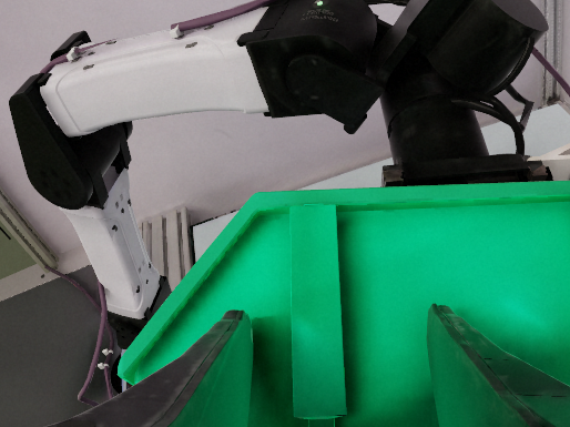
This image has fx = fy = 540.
lateral correction for the surface at [398, 281]:
Right.
the surface at [261, 0] lateral side vs the fingertips:
Left.
fingertips to the surface at [261, 0] along approach axis:
0.250 m.
end effector to the surface at [398, 281] axial:
0.014 m.
